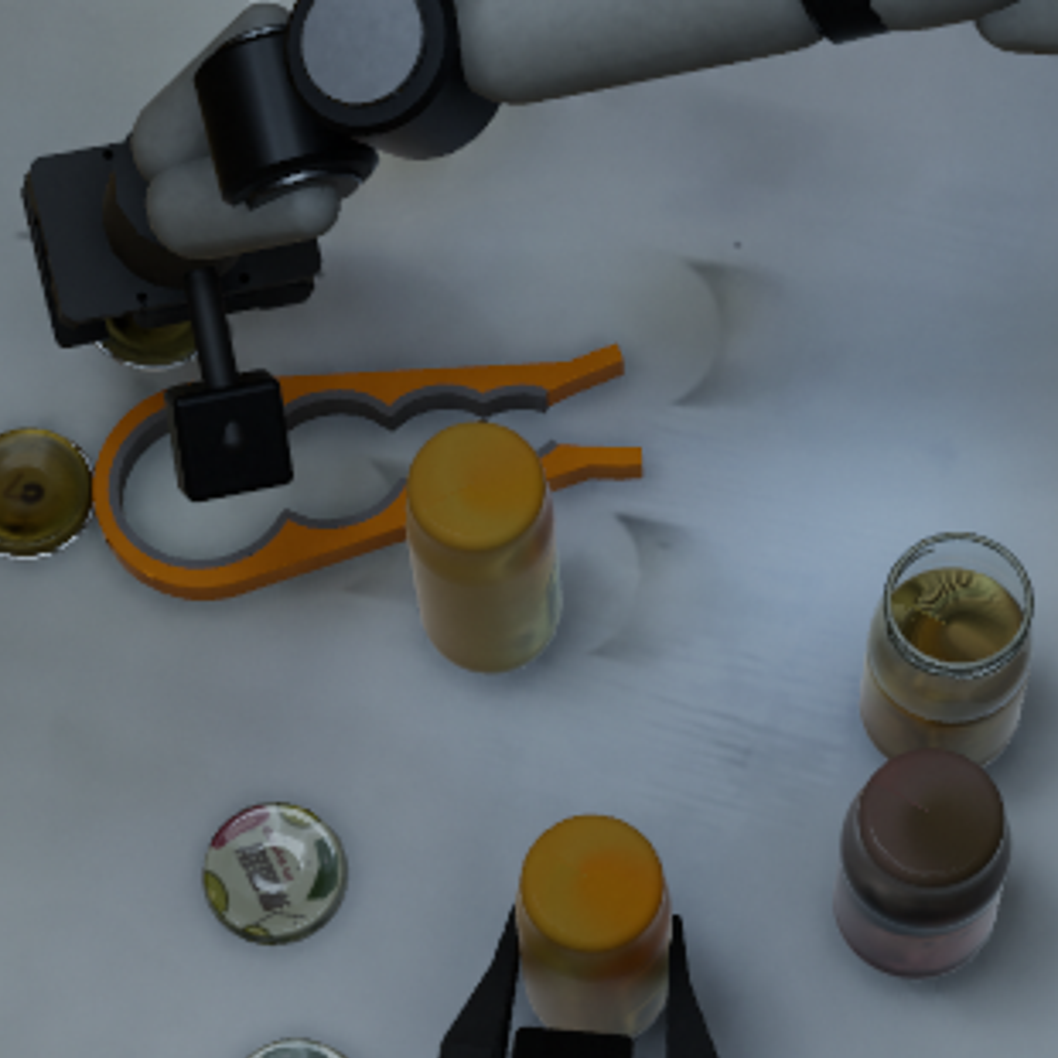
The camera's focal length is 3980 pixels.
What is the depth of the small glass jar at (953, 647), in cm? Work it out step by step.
Actual span ≈ 6.2 cm
Endpoints: (867, 641), (1033, 654)
Span in pixels = √((1033 - 867)² + (654 - 641)²) = 167 px
Depth = focal length · actual span / span in pixels = 3980 · 6.2 / 167 = 147.8 cm
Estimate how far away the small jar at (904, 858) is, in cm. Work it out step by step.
Actual span ≈ 6.1 cm
Endpoints: (840, 843), (1003, 883)
Span in pixels = √((1003 - 840)² + (883 - 843)²) = 168 px
Depth = focal length · actual span / span in pixels = 3980 · 6.1 / 168 = 144.5 cm
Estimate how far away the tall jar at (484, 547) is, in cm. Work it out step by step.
Actual span ≈ 5.6 cm
Endpoints: (409, 553), (555, 542)
Span in pixels = √((555 - 409)² + (553 - 542)²) = 146 px
Depth = focal length · actual span / span in pixels = 3980 · 5.6 / 146 = 152.7 cm
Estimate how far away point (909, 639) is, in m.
1.496
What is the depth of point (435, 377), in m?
1.628
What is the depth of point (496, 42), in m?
1.332
